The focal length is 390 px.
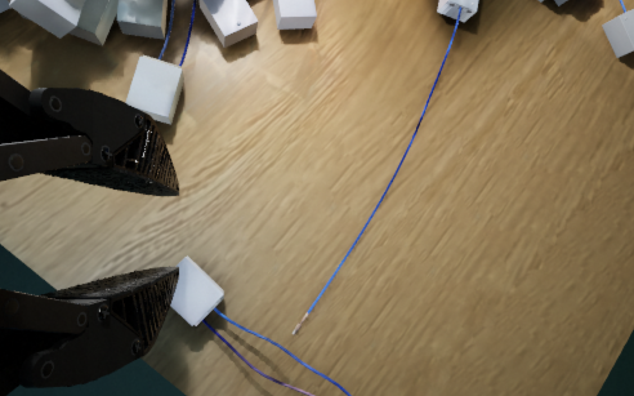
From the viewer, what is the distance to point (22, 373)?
98 millimetres

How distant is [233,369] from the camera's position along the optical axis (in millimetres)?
246

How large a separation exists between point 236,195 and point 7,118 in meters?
0.16

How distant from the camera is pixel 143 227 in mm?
241

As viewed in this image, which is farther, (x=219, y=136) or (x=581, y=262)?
(x=581, y=262)

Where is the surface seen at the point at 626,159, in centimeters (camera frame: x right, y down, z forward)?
(27.0, -3.4, 34.0)

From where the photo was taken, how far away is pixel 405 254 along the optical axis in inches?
11.07

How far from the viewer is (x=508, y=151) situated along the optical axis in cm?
31.1

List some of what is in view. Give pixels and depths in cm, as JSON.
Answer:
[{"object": "light grey block", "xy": [633, 23], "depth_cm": 33.3}, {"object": "white rectangular block", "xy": [165, 87], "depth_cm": 23.5}]

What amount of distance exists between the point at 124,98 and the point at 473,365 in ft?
0.99

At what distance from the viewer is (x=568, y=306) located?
31.2 cm

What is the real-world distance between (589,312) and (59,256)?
38.5 centimetres

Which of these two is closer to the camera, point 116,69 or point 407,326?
point 116,69

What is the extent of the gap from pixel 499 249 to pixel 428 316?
0.08 meters

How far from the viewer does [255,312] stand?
25.3cm

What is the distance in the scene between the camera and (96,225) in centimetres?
23.5

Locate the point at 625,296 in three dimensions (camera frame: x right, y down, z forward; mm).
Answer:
(258, 82, 326)

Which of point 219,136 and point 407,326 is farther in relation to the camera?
point 407,326
